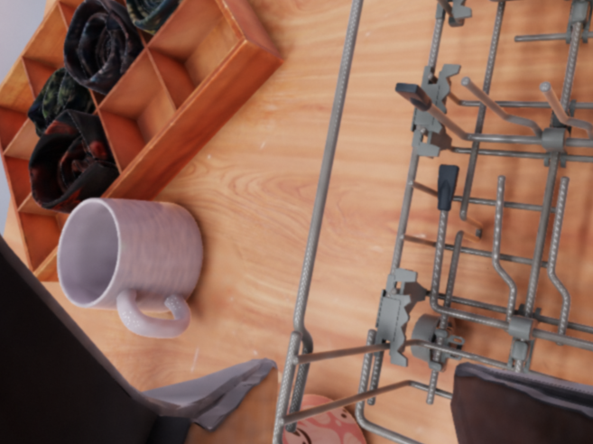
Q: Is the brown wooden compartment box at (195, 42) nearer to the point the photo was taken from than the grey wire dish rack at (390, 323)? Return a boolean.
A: False
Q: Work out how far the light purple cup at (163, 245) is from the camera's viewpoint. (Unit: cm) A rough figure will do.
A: 45
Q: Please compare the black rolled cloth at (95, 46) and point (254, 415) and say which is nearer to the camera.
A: point (254, 415)
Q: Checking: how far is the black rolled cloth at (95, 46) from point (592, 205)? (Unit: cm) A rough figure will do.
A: 47
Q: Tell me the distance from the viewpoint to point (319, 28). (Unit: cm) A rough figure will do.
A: 43
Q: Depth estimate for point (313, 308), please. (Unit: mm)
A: 407
